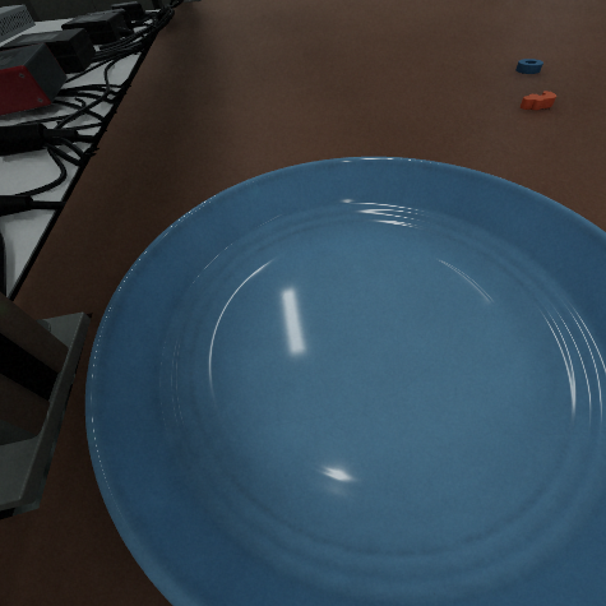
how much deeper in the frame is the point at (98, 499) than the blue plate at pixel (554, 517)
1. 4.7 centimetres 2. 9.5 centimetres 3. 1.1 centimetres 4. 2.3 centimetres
4

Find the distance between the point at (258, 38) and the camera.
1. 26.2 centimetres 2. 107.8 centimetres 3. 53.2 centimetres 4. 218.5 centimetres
3

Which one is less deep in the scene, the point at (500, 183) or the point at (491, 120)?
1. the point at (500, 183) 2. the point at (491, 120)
1

